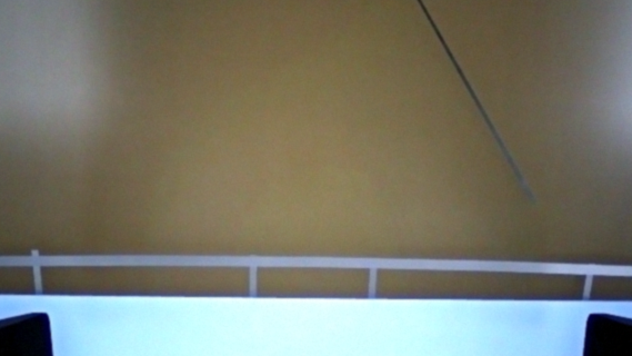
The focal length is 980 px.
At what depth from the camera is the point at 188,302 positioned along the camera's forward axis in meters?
0.163

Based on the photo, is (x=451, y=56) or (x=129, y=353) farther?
(x=129, y=353)

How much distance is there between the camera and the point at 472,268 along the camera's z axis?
16.2 centimetres

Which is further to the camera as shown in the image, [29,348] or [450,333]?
[450,333]

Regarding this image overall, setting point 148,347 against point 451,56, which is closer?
point 451,56

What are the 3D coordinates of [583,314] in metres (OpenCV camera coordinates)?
(0.045, 0.023, 0.165)

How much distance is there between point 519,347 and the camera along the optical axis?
168mm

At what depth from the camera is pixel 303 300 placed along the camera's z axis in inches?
6.43

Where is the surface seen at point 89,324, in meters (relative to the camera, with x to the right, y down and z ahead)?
(-0.038, 0.025, 0.165)

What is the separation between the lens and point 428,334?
167mm

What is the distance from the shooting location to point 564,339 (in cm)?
16.7

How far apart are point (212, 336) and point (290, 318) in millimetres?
14

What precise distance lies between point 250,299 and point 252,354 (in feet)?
0.037

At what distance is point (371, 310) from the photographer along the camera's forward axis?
0.539 feet

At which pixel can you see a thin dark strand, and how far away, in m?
[443,42], 0.146 m

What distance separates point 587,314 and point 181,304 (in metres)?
0.068

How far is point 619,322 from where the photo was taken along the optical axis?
13.7 cm

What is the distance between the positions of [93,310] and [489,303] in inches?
2.62
